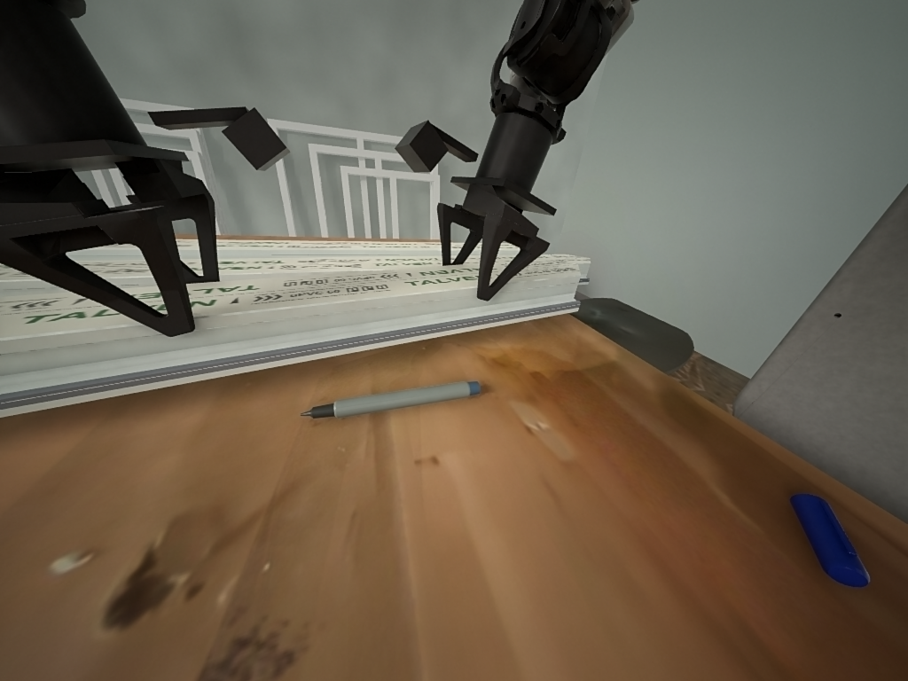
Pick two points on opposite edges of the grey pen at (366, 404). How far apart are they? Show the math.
Actual span: about 13.2 cm
Edges: (300, 415), (479, 386)
Apparent span = sqrt((479 - 300)^2 + (415 - 386)^2) = 181 px
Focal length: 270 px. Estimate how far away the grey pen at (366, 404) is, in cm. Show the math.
Depth = focal length * actual span / apparent span = 270 * 13.2 / 181 = 19.7 cm
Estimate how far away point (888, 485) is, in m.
0.20
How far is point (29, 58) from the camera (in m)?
0.12
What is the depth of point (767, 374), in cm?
27.7
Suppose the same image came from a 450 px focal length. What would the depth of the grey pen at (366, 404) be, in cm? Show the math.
Depth = focal length * actual span / apparent span = 450 * 13.2 / 181 = 32.8 cm
